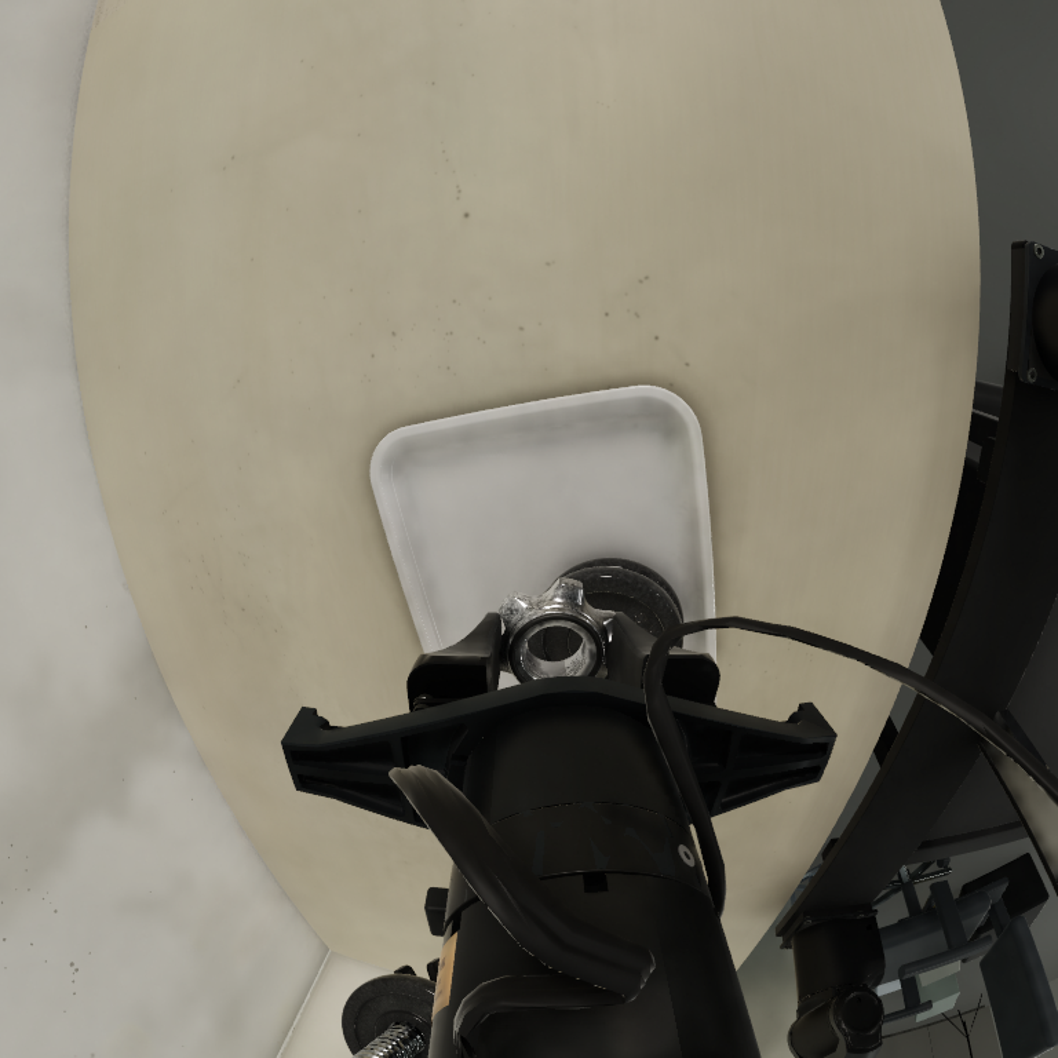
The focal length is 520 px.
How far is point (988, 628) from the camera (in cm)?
25.2
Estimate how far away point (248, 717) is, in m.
0.454
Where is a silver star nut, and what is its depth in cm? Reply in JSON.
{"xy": [529, 613], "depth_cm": 20.0}
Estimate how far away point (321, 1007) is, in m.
0.610
